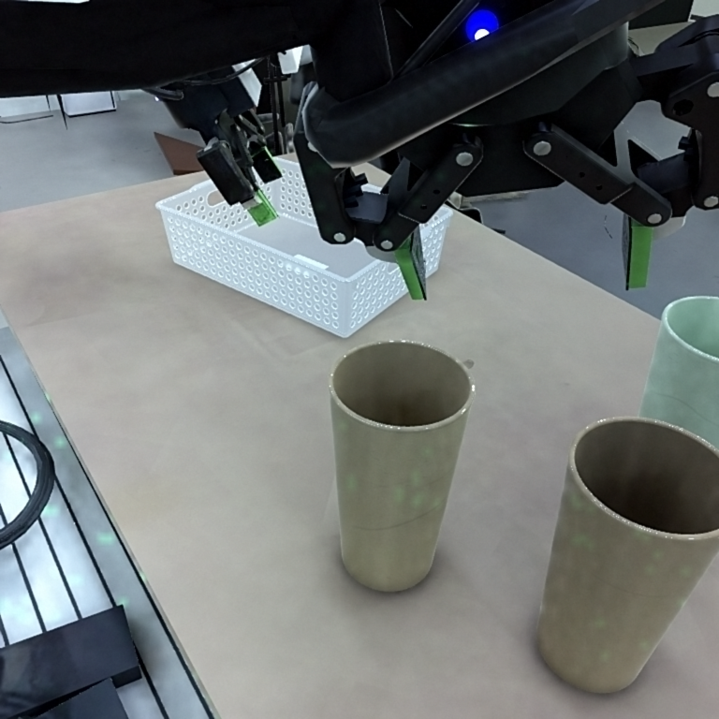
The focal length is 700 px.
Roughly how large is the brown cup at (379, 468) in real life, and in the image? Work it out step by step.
True size ≈ 17.0 cm
Edges: (352, 576), (413, 340)
Size in pixels = √((413 - 352)² + (576 - 340)²) = 244 px
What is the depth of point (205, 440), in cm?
60.2
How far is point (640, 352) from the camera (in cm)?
72.9
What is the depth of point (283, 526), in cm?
52.8
